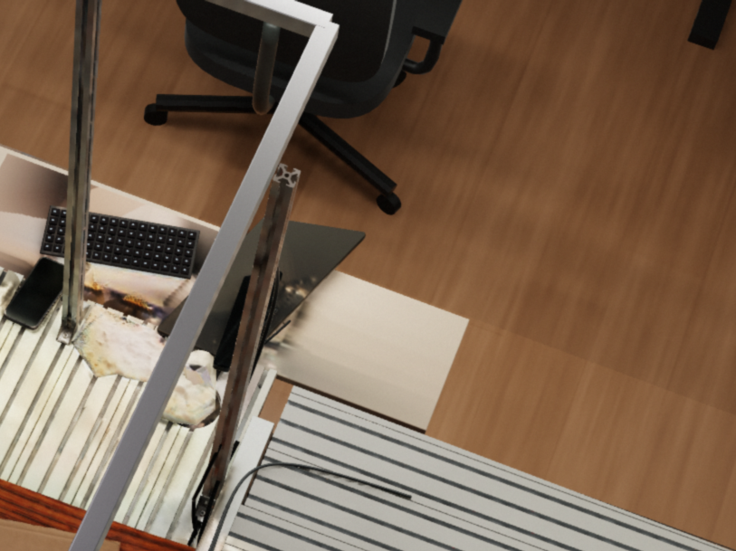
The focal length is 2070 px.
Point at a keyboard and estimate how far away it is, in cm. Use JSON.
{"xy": [160, 247], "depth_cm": 388.2}
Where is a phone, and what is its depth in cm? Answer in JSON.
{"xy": [37, 289], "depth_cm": 381.9}
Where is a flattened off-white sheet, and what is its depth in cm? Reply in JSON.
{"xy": [124, 343], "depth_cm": 378.4}
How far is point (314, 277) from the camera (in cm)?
386.5
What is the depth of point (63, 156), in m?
4.853
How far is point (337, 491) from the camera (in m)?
3.600
